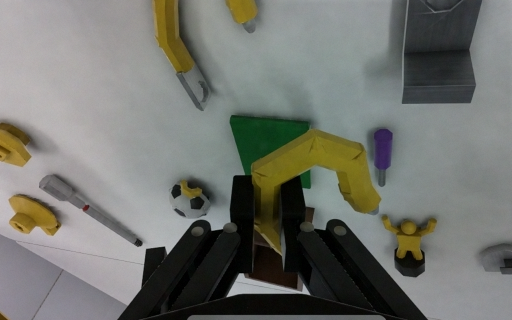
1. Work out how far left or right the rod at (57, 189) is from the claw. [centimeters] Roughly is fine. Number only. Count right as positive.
-23
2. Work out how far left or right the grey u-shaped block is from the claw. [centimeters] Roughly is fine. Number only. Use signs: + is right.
7
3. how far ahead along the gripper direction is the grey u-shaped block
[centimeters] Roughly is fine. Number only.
2
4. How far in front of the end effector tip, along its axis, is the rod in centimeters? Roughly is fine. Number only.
18
